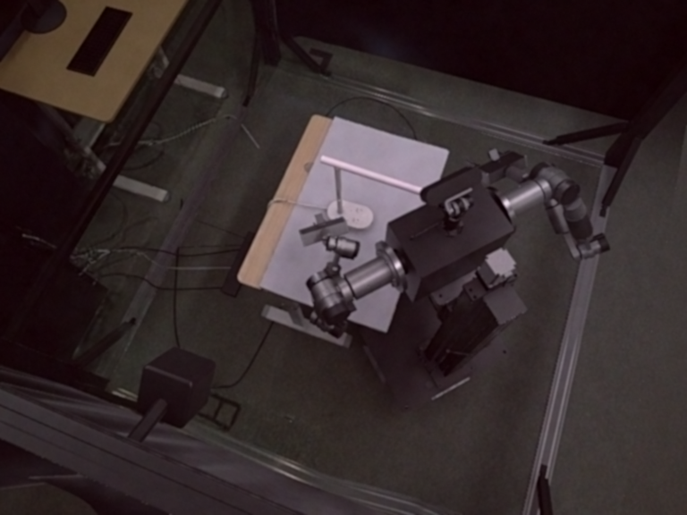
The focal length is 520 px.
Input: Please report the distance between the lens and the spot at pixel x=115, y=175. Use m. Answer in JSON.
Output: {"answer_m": 2.02}
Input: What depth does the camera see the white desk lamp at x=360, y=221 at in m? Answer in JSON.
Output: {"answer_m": 1.99}
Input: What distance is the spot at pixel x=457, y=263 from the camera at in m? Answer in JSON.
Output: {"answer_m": 1.40}
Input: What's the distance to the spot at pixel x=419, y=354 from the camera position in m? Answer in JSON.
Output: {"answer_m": 2.08}
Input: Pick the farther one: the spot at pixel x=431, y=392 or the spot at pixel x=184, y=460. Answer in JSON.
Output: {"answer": "spot at pixel x=431, y=392"}
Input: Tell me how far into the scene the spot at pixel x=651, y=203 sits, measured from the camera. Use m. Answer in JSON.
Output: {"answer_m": 2.72}
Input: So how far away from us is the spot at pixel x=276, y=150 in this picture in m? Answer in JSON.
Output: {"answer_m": 2.89}
